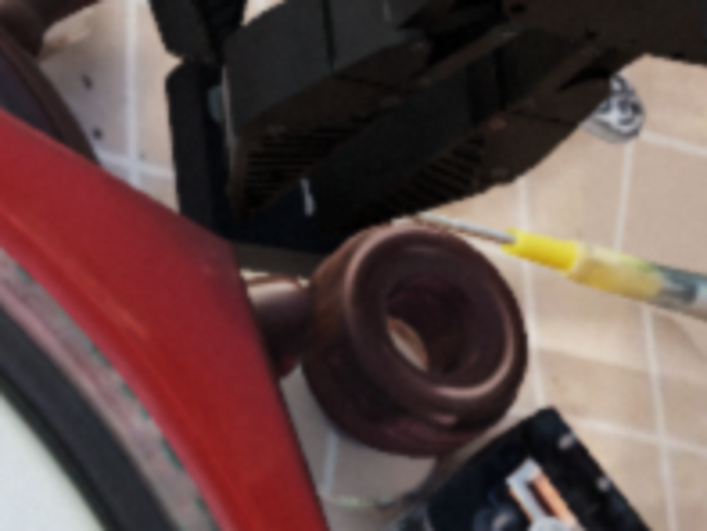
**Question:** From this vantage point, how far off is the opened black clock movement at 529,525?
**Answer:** 67.4 centimeters

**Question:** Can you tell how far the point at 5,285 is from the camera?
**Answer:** 53.4 centimeters

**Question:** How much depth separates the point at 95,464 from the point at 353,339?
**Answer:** 8.9 centimeters

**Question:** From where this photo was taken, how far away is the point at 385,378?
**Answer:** 62.4 centimeters

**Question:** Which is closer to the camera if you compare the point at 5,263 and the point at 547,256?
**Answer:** the point at 5,263

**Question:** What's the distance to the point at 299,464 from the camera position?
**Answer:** 55.1 centimeters

